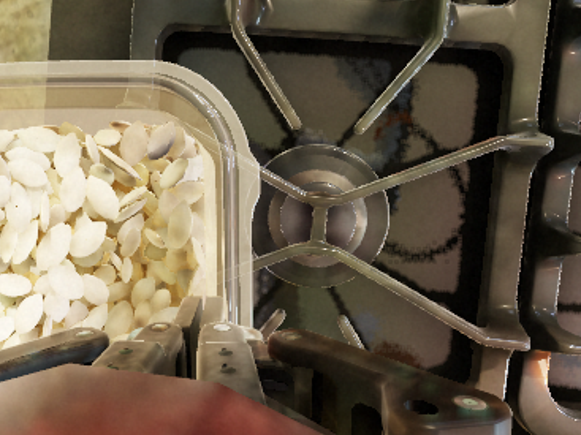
> Distance from camera to the grate at (342, 15): does it exceed 6.8 inches? Return a boolean.
True
> Distance from camera to the spot at (577, 208): does it exceed 20 inches? Return a boolean.
False
> Distance from camera to the spot at (201, 282): does it exceed 18 inches? Return a boolean.
False
> Distance from camera to the spot at (189, 328): does it exceed 10 inches? Return a boolean.
False
> Distance from camera to the spot at (271, 342): does it exceed 2.7 inches? Return a boolean.
True
> Distance from camera to the spot at (361, 71): does it exceed 8 inches? Return a boolean.
True
> Compute the norm of the vector from the spot at (201, 282) to the spot at (284, 78).
Looks like 6.4 inches.
